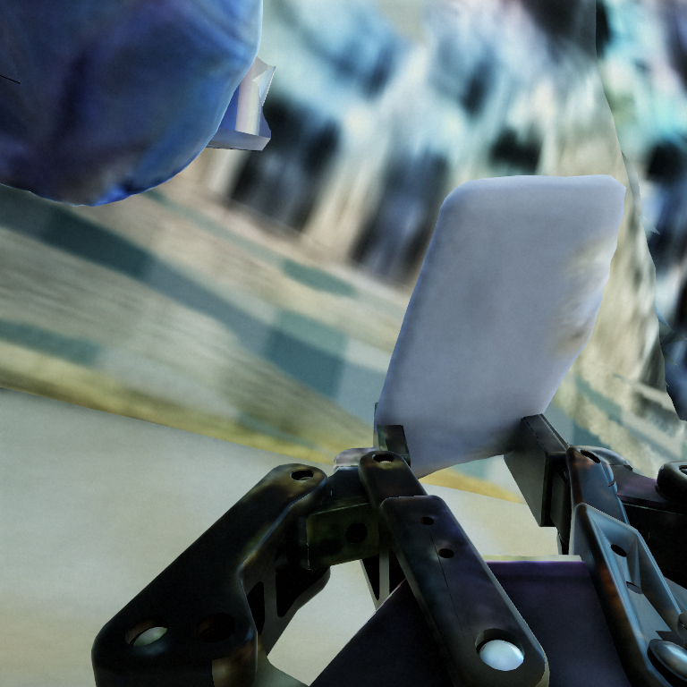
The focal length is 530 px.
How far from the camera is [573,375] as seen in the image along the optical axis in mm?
327

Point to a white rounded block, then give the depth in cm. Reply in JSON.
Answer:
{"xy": [518, 284], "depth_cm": 13.4}

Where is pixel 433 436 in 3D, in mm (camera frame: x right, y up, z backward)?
(26, -27, -151)

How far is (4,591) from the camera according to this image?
17.4 cm

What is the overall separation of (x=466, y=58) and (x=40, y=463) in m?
0.312

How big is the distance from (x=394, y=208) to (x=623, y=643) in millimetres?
239

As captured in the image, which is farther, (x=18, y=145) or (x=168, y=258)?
(x=168, y=258)

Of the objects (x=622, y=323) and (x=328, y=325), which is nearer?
(x=328, y=325)

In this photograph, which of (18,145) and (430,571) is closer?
(430,571)

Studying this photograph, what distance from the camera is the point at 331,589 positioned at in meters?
0.223

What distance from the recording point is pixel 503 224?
5.00 inches

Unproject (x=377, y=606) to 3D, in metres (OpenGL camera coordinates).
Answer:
(0.007, -0.055, -0.110)

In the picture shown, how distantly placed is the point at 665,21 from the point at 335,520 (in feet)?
1.537

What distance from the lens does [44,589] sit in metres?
0.179

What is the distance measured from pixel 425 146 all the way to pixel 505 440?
0.195 meters

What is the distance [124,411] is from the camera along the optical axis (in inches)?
8.34

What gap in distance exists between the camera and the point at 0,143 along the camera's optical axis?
0.417 feet

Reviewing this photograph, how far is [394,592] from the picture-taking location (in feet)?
0.290
